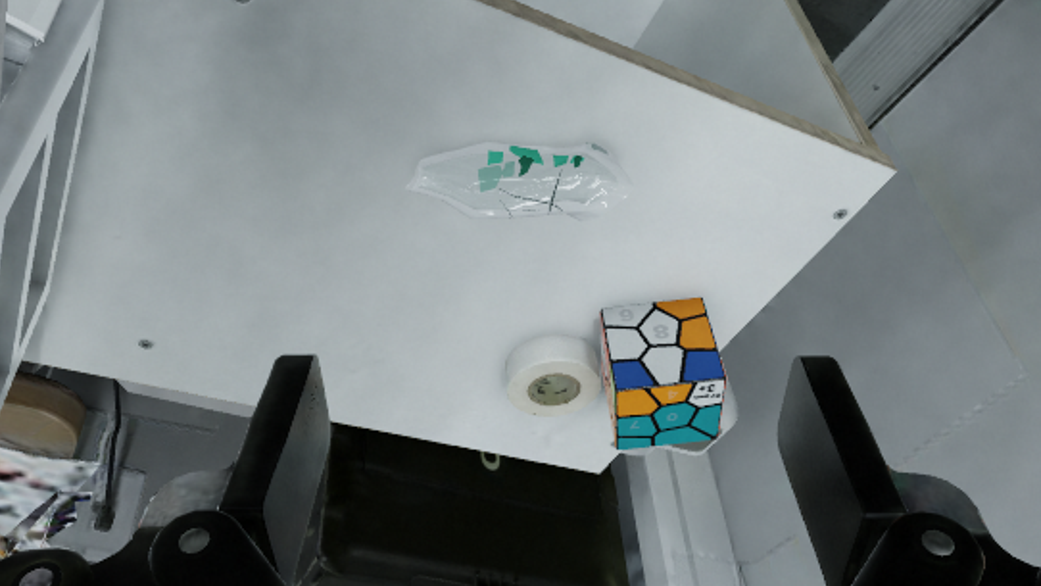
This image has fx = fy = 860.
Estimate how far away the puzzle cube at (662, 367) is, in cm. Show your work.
Physical span: about 7.9 cm
Edges: (655, 301), (671, 443)
Apparent span = sqrt((671 - 655)^2 + (443 - 301)^2) = 143 px
Distance = focal length * physical span / apparent span = 860 * 7.9 / 143 = 47.5 cm
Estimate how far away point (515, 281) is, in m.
0.458
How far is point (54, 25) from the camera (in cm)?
28.7
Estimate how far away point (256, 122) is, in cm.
37.2
